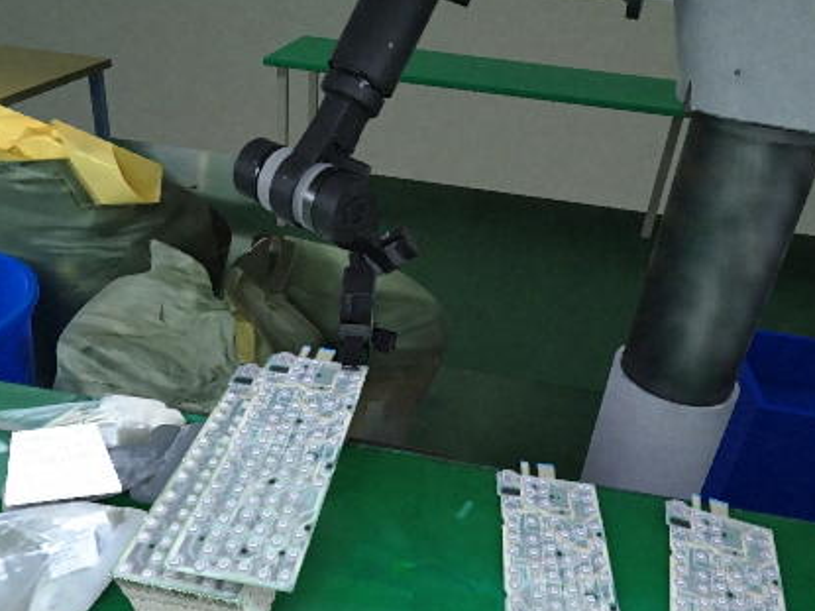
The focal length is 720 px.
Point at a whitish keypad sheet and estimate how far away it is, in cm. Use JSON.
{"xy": [240, 503], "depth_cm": 71.4}
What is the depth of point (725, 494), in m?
1.765
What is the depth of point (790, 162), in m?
0.824
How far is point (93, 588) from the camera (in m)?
0.721
